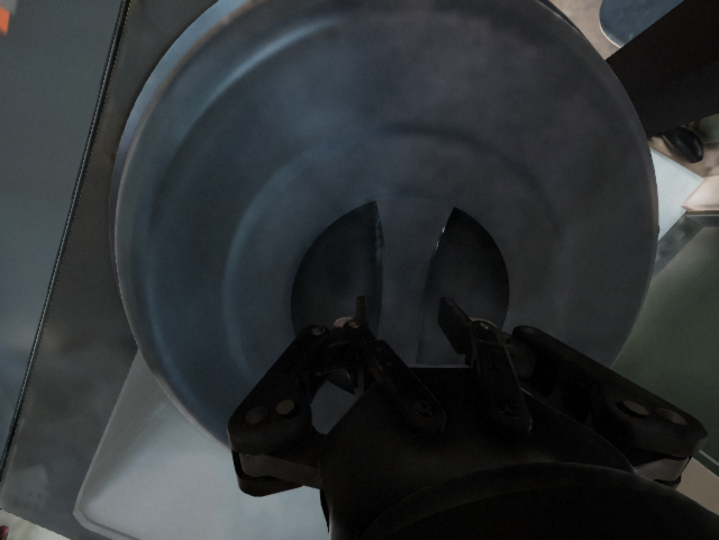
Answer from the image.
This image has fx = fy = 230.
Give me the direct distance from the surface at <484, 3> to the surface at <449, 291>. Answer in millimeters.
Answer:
Straight-line distance, the surface at <484, 3> to the surface at <449, 291>: 160 millimeters.
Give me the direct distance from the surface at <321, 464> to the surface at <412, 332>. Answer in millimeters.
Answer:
Straight-line distance, the surface at <321, 464> to the surface at <412, 332>: 111 millimeters.
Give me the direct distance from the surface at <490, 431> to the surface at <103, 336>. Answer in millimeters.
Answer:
Straight-line distance, the surface at <490, 431> to the surface at <103, 336>: 323 millimeters.
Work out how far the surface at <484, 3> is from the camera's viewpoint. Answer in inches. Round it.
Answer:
The surface at <484, 3> lies at roughly 4 inches from the camera.
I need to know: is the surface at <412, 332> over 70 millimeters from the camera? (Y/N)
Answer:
Y
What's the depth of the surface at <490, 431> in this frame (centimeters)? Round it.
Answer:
The surface at <490, 431> has a depth from the camera of 7 centimeters.
